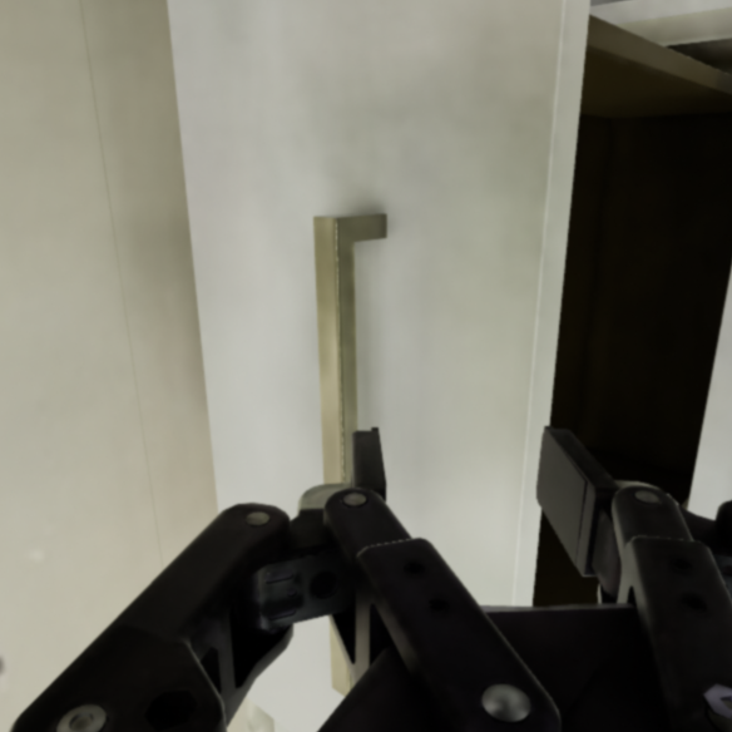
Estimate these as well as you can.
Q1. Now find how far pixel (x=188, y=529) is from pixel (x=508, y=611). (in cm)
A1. 90.6 centimeters.

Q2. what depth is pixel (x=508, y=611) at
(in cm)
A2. 9.4 centimeters.

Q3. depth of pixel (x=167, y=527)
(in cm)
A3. 89.9 centimeters.

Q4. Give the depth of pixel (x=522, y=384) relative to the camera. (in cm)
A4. 23.6 centimeters.

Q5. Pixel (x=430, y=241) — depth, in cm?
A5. 24.9 centimeters.

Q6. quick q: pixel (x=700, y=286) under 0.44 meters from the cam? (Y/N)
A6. N.

